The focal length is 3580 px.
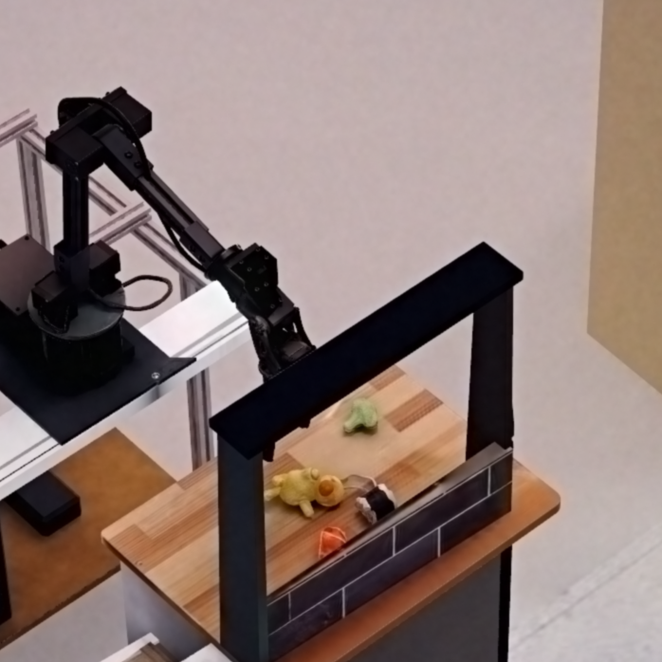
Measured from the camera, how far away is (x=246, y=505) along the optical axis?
341.0cm

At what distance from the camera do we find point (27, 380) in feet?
12.641

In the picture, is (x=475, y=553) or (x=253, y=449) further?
(x=475, y=553)

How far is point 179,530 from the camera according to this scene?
3.725 m

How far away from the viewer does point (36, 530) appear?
4.318m

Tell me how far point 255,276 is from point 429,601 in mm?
404

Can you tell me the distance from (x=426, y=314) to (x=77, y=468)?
1038 millimetres

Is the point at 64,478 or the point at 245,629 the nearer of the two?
the point at 245,629

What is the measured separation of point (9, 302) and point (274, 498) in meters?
0.369

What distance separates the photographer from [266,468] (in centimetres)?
378.3

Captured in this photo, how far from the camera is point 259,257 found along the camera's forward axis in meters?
3.526

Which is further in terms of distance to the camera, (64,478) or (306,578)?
(64,478)

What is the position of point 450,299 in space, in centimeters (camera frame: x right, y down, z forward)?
(11.6, -3.1, 346.1)

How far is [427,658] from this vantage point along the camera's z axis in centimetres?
380.1

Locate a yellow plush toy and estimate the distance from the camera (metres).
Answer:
(298, 482), 3.728 metres

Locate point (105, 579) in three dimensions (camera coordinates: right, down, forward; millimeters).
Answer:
(-269, 298, 4276)

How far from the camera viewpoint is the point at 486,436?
3682mm

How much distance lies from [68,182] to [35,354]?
10.34 inches
